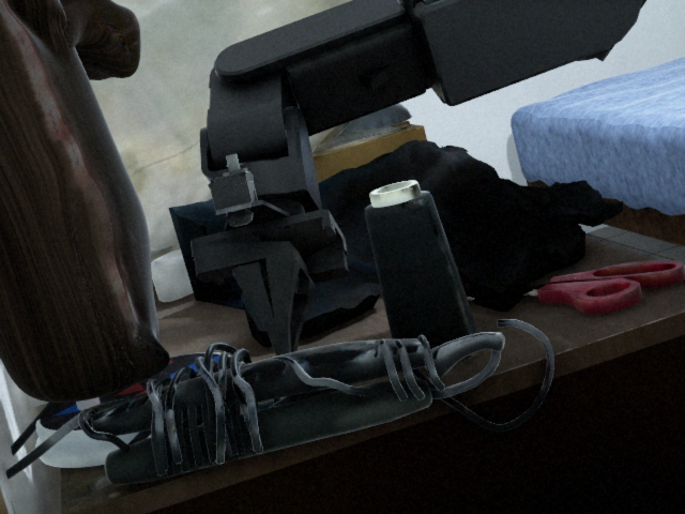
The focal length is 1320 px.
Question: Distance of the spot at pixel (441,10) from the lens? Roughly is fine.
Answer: It's about 0.96 m away.

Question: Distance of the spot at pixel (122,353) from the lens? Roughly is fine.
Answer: It's about 0.82 m away.

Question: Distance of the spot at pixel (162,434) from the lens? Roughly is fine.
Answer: It's about 0.76 m away.

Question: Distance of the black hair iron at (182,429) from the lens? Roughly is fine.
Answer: It's about 0.77 m away.

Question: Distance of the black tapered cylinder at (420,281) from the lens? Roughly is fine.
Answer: It's about 0.84 m away.

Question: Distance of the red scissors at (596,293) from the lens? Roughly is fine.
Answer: It's about 0.91 m away.

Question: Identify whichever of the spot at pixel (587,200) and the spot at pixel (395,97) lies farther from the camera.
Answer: The spot at pixel (587,200) is further away.

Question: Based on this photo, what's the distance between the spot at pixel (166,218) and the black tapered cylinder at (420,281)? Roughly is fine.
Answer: Looks like 0.52 m.

